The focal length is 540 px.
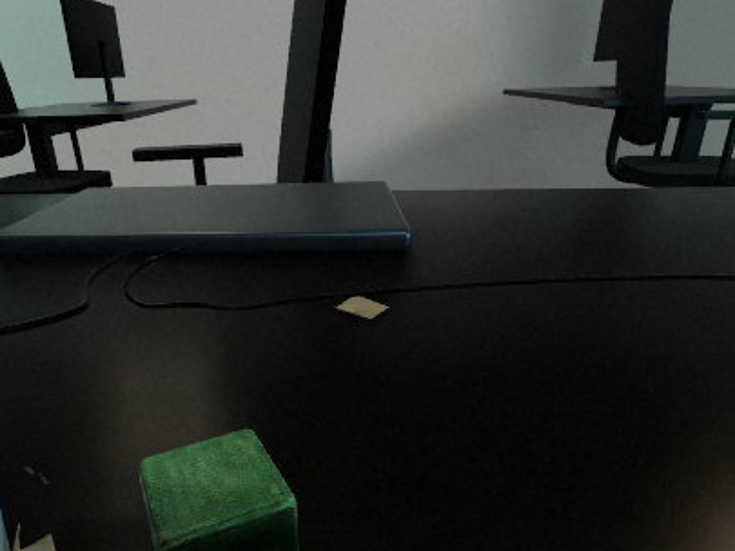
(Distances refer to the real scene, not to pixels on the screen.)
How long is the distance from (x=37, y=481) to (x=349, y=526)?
96 millimetres

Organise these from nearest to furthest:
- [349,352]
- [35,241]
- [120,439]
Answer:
[120,439]
[349,352]
[35,241]

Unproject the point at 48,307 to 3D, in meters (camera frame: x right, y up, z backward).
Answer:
(-0.173, -0.018, -0.268)

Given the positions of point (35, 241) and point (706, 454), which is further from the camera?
point (35, 241)

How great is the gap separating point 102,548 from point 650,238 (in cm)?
38.6

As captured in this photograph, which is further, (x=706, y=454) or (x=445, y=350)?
(x=445, y=350)

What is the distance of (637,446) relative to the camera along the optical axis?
0.582 ft

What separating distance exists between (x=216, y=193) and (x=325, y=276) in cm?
19.8

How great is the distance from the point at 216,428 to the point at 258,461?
0.064 metres

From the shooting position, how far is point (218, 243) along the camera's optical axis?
347mm

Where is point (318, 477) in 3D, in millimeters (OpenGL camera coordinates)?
(-16, -61, -156)

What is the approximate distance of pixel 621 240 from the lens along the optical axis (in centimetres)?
39.3

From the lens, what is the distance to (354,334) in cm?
24.7

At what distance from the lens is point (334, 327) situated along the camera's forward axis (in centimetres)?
25.4

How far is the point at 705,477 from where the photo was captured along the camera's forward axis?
0.165m

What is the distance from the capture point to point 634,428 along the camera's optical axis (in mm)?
186

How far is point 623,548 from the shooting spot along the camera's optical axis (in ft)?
0.453

